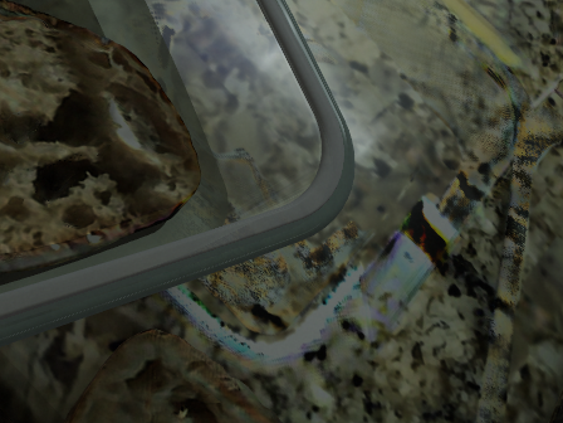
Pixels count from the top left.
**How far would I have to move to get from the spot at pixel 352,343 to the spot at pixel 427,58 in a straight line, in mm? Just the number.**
132

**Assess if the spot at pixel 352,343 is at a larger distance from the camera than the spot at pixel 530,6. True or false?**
False

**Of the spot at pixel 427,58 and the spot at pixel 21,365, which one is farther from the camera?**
spot at pixel 427,58

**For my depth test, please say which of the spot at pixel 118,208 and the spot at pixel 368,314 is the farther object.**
spot at pixel 368,314

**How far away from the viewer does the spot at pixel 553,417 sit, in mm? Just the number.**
243

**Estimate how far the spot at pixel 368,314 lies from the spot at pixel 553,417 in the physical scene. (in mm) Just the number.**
68

